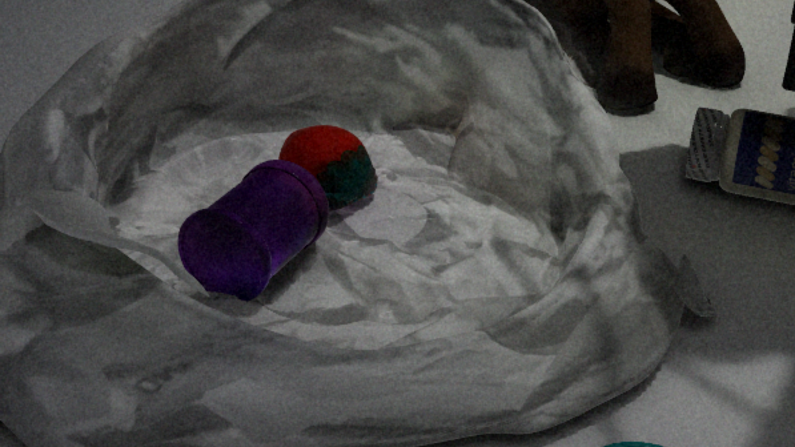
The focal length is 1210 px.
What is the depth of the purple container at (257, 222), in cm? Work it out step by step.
True span: about 4.2 cm
Opposite edges: (217, 200), (283, 266)
Span in pixels = sqrt((283 - 217)^2 + (266 - 200)^2) = 93 px
Distance = focal length * true span / span in pixels = 1210 * 4.2 / 93 = 54.6 cm
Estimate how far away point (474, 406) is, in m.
0.48
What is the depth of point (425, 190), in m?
0.64
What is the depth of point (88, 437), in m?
0.45
